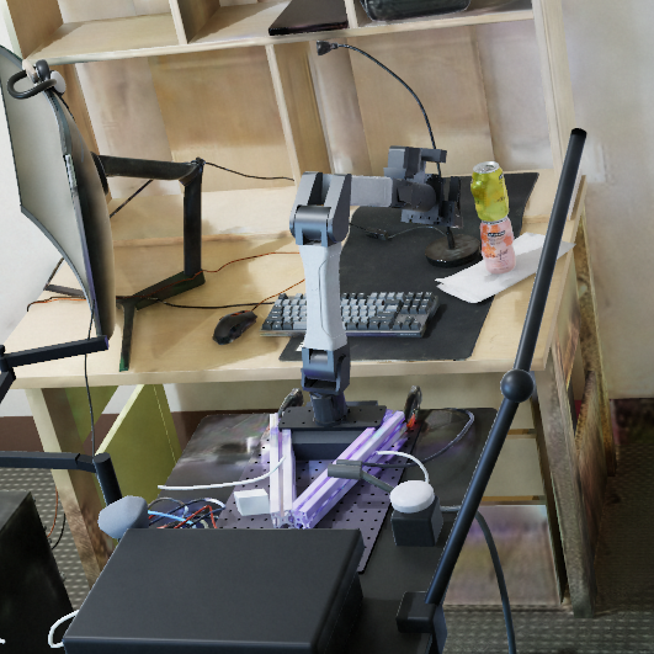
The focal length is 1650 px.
Q1. How far does the camera sit from the black computer monitor at pixel (53, 176)? Round it. Answer in a sentence.
A1. The camera is 356 centimetres from the black computer monitor at pixel (53, 176).

Q2. Work out how far the black computer mouse at pixel (224, 331) is from the camera's viewpoint. Round it. Tell me briefly.
A2. Roughly 346 centimetres.

Q3. Does the white folded paper at pixel (476, 291) or the black box at pixel (208, 616) sit farther from the camera? Answer in a sentence.
A3. The white folded paper is further.

Q4. distance from camera to the black gooseneck desk lamp at pixel (464, 250)? Round it. Tell me briefly.
A4. Roughly 358 centimetres from the viewpoint.

Q5. how far apart the black box at pixel (208, 616) and the white folded paper at pixel (476, 291)
Round it. Tell me briefly.
A5. Looks like 119 centimetres.

Q6. Is the spot at (344, 521) or is the spot at (547, 202) the farther one from the camera? Answer in a sentence.
A6. The spot at (547, 202) is the more distant one.

